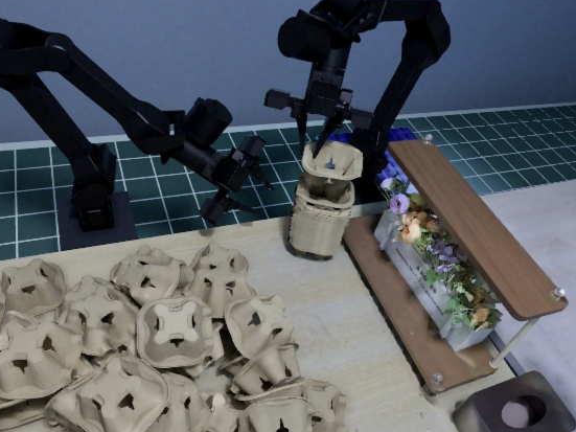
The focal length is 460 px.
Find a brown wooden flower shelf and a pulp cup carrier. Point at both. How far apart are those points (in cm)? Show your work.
Brown wooden flower shelf: at (462, 220), depth ~ 75.9 cm
Pulp cup carrier: at (269, 367), depth ~ 67.0 cm
Difference in the image plane ~ 38.1 cm
Depth difference = 75.9 - 67.0 = 8.9 cm
Straight-line distance = sqrt(difference in the image plane**2 + depth difference**2) = sqrt(38.1**2 + 8.9**2) = 39.1 cm
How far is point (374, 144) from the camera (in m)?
1.008
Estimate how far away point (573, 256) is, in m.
1.118
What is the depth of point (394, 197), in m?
0.860
